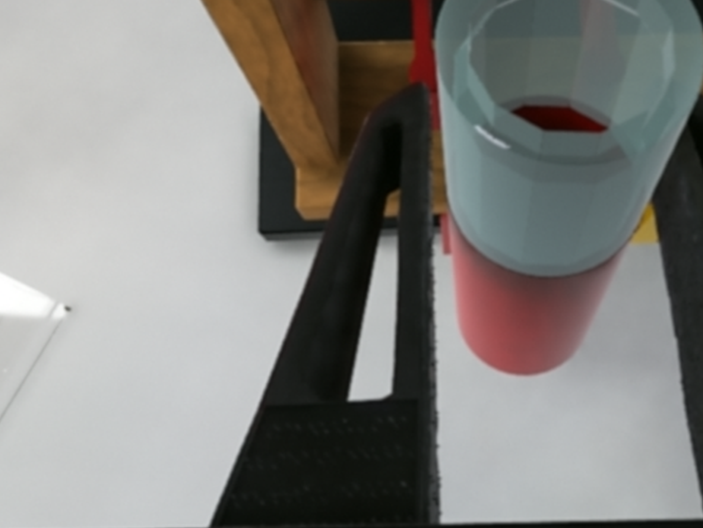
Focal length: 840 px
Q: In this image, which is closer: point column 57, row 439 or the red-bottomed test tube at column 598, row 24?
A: red-bottomed test tube at column 598, row 24
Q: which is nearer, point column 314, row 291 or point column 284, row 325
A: point column 314, row 291
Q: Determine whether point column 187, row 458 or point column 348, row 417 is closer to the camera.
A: point column 348, row 417
